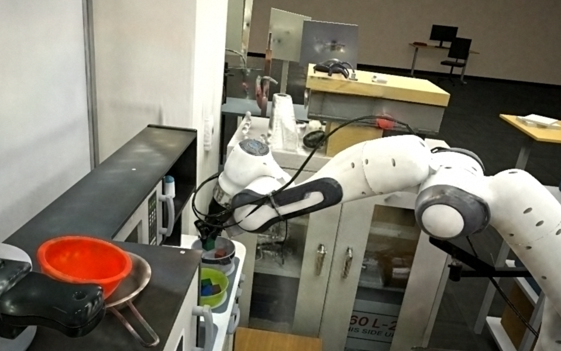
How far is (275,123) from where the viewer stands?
5.308 feet

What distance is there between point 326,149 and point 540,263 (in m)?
0.963

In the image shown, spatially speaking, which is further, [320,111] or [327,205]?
[320,111]

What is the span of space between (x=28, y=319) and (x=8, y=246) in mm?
114

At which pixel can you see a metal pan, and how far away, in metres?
[140,279], 0.580 metres

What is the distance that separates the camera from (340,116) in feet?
5.180

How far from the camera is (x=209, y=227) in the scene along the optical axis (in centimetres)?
115.9

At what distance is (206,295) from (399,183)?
584 mm

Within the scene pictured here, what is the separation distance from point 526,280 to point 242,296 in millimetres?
1342

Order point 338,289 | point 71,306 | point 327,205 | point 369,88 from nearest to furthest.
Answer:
1. point 71,306
2. point 327,205
3. point 369,88
4. point 338,289

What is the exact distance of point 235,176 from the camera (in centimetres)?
100.9

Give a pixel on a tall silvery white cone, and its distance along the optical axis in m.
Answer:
(282, 113), 1.602 m

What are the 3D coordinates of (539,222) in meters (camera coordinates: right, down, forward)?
(0.436, 0.080, 0.749)

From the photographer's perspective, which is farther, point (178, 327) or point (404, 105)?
point (404, 105)

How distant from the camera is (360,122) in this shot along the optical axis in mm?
1577

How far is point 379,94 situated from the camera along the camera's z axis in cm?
153.2

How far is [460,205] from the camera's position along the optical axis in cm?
73.8

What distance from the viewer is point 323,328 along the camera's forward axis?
189.6 cm

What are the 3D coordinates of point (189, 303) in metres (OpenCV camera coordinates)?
(-0.128, 0.180, 0.623)
